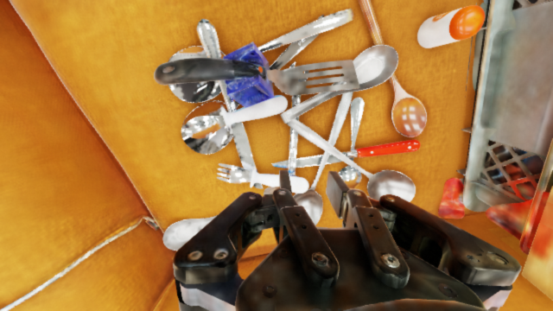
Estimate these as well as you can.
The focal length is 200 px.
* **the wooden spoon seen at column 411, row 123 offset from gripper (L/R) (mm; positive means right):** +166
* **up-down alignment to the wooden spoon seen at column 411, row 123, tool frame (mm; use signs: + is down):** -29
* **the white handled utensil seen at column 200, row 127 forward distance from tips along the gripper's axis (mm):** 80
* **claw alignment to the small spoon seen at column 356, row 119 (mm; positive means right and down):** +88, -35
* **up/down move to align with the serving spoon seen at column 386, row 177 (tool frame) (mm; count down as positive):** +57
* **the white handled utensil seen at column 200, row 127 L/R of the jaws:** left
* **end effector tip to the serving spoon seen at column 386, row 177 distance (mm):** 204
